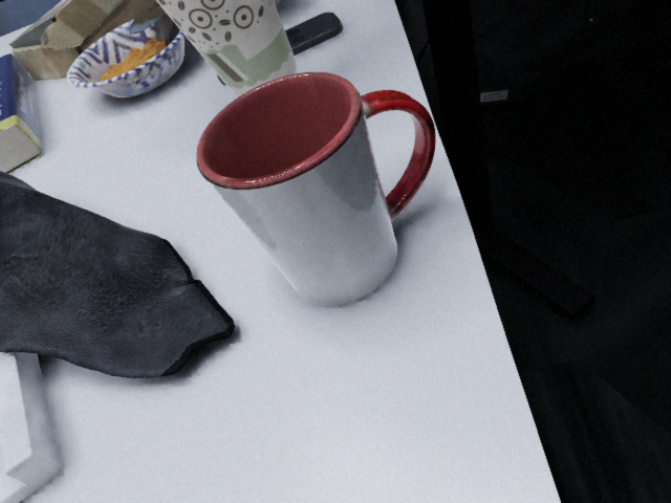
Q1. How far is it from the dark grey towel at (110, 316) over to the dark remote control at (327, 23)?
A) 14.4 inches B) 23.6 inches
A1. A)

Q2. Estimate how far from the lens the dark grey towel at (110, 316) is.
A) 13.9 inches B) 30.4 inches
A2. A)

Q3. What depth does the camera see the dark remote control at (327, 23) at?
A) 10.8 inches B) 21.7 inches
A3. B)

